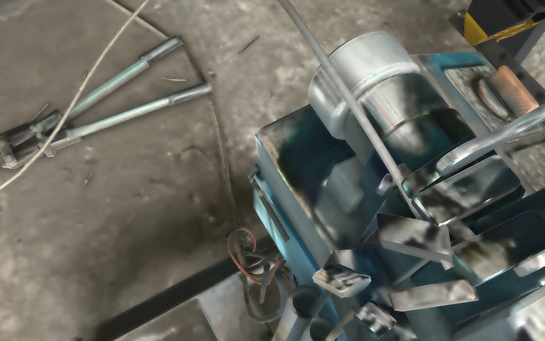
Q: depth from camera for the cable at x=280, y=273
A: 61.8 cm
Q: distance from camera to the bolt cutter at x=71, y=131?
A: 142.9 cm
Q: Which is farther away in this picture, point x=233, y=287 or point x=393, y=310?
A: point x=233, y=287
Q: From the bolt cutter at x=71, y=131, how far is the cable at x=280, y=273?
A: 98.3 cm
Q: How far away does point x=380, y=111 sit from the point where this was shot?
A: 37.2 cm
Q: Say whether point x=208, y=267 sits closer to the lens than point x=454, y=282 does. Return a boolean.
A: false
